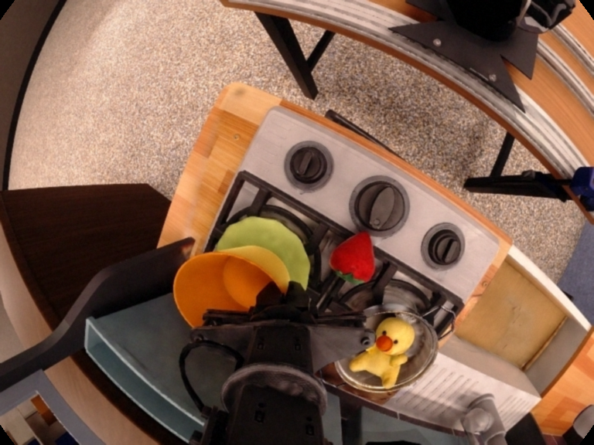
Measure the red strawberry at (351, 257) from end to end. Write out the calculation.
True size ≈ 3.9 cm
Opposite edges: (347, 239), (357, 284)
Size in the image = √((357 - 347)² + (284 - 239)²) = 46 px
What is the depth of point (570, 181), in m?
0.157
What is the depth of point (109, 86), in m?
0.934
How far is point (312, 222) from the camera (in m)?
0.242
